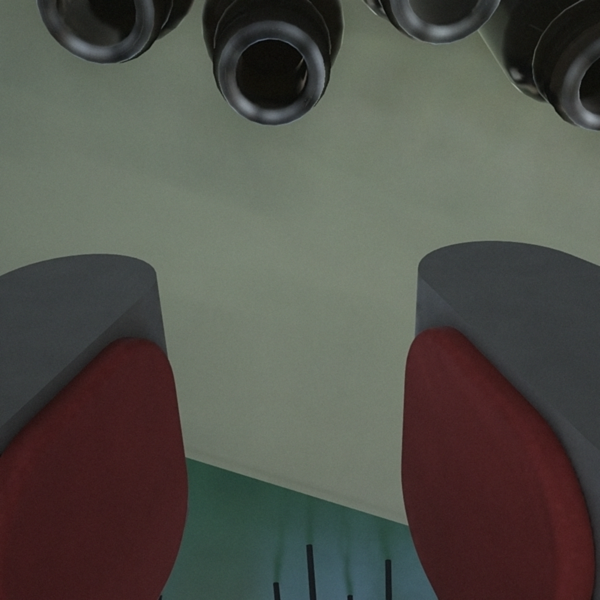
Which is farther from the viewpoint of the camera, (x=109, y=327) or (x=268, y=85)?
(x=268, y=85)

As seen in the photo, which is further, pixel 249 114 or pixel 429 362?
pixel 249 114

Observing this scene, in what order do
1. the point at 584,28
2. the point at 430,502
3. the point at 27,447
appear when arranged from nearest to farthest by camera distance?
the point at 27,447, the point at 430,502, the point at 584,28

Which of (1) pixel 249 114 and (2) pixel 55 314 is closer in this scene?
(2) pixel 55 314

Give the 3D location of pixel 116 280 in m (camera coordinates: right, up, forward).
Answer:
(-0.020, 0.002, 0.072)

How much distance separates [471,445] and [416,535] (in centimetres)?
2.3

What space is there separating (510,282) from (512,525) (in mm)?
27

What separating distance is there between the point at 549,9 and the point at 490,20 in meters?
0.015

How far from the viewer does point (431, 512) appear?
69 mm

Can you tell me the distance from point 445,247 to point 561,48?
0.137 feet

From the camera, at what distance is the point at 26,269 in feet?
0.249

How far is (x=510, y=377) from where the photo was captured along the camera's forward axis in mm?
53

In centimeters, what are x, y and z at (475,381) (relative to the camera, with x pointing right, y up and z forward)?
(1.5, -0.7, 5.5)

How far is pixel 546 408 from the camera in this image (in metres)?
0.048

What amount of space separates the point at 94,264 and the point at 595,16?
0.258ft

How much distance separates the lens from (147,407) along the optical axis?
6.5cm

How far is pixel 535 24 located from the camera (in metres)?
0.103

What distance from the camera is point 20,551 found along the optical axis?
47mm

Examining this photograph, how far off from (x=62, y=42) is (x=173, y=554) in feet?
0.224

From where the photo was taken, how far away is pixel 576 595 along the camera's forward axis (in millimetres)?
45

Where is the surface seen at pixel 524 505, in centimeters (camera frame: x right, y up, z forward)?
(1.7, -1.6, 4.9)

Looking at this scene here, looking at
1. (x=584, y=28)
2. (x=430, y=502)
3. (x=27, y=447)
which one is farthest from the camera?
(x=584, y=28)

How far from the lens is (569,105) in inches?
3.77
